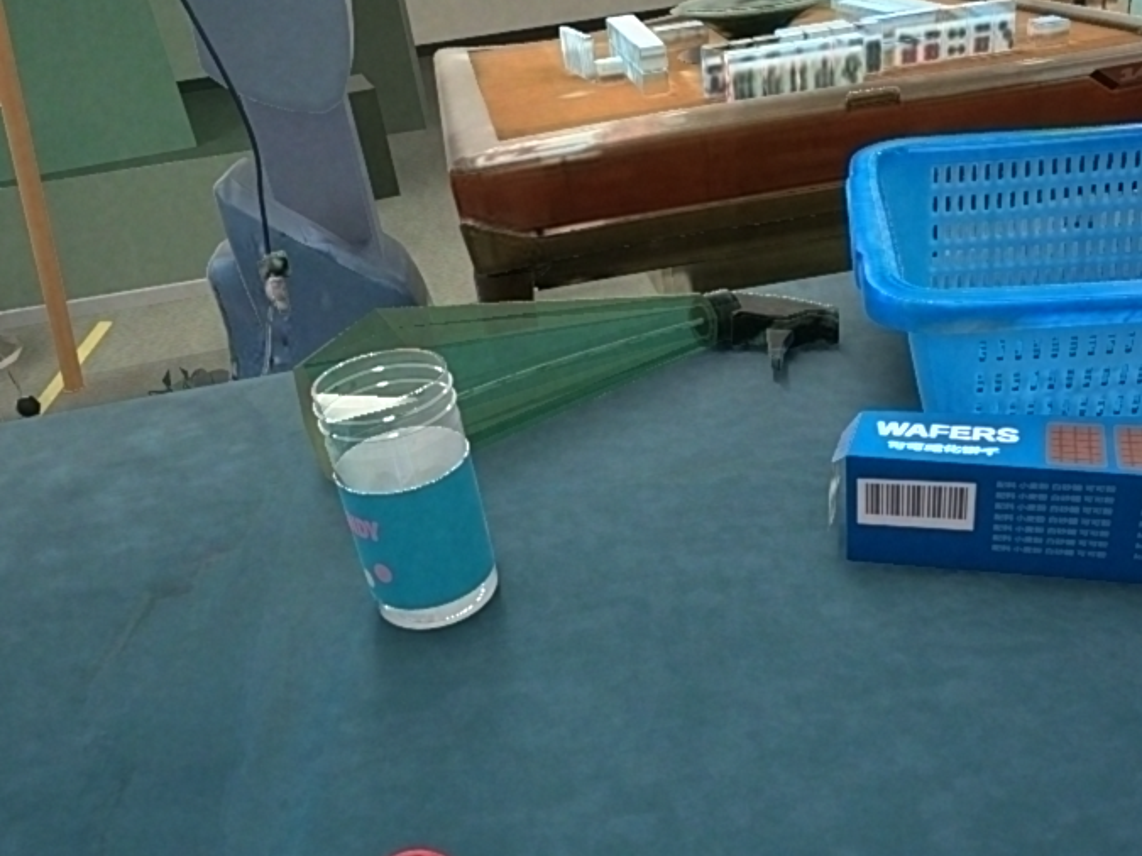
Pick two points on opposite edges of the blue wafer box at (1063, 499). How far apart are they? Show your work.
Real size ~ 6.8 cm
Endpoints: (1062, 576), (1066, 414)
Size in pixels = sqrt((1066 - 1062)**2 + (576 - 414)**2) = 162 px
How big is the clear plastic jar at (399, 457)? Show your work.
Real size ~ 11.6 cm
Endpoints: (371, 353), (445, 623)
Size in pixels = sqrt((445 - 371)**2 + (623 - 353)**2) = 280 px
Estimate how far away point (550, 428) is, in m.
0.582
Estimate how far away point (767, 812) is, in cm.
33.3
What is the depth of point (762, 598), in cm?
42.9
